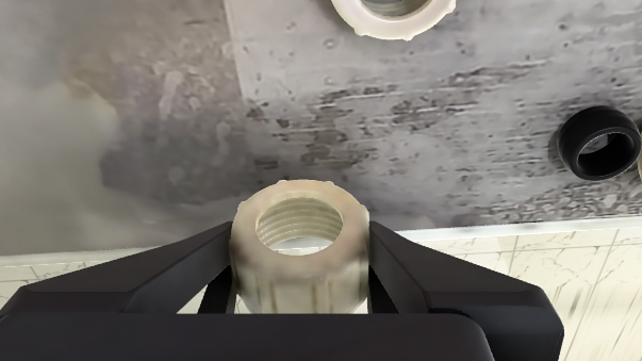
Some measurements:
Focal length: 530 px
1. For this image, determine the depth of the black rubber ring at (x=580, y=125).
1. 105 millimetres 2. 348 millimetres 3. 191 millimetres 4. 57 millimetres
3.
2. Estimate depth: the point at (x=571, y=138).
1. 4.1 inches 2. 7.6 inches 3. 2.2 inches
2.
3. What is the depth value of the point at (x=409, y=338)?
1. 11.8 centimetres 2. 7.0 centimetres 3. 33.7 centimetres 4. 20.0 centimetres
2.
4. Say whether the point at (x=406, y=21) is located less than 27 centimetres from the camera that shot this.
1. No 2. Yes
2.
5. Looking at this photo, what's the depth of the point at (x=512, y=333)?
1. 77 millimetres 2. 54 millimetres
1.
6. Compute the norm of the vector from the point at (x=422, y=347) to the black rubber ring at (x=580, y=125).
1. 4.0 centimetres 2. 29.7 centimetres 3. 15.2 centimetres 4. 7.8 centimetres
3.
